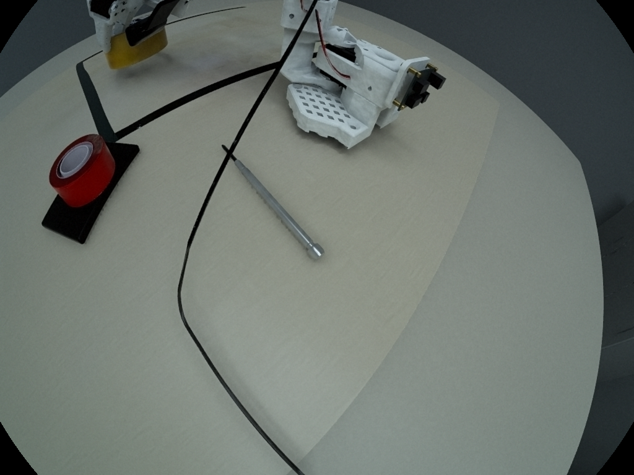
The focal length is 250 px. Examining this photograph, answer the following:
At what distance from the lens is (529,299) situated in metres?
0.19

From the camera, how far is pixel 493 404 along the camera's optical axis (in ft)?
0.45

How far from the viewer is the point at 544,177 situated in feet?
1.06

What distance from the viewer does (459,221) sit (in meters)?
0.20

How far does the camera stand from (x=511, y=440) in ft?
0.39

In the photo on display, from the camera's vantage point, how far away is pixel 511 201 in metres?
0.25

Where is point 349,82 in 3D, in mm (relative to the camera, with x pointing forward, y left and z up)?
(174, -26, 123)

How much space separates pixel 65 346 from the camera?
0.09 m

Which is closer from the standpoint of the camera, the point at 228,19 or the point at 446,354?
the point at 446,354

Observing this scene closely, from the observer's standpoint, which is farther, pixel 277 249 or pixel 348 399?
pixel 277 249

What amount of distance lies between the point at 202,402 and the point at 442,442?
0.16 m

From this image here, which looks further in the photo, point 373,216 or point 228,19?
point 228,19

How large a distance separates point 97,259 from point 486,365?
0.30 metres

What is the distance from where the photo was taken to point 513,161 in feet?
1.01

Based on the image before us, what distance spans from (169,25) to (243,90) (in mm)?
414

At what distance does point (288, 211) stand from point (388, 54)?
15.2cm

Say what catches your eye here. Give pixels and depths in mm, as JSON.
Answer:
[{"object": "small red tape roll", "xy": [77, 177], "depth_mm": 113}, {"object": "thin metal rod", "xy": [314, 248], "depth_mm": 152}]

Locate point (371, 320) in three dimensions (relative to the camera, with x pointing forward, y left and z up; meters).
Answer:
(0.145, -0.033, -0.050)
